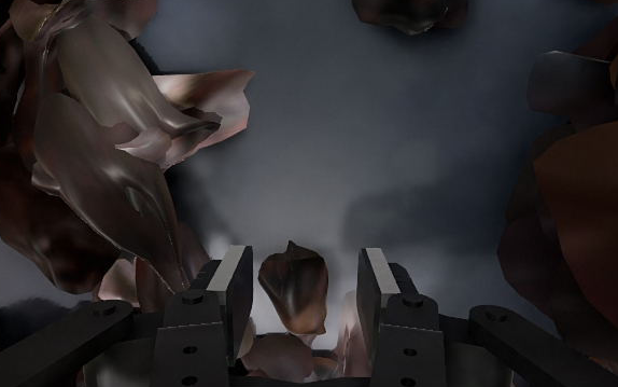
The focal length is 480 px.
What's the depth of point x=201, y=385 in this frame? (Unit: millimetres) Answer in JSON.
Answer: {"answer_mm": 73}
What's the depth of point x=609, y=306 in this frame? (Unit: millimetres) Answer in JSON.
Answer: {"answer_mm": 83}
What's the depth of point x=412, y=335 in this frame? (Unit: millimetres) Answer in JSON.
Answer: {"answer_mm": 88}
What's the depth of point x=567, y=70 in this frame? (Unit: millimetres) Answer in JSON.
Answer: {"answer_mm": 134}
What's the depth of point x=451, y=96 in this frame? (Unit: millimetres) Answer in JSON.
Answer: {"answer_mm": 181}
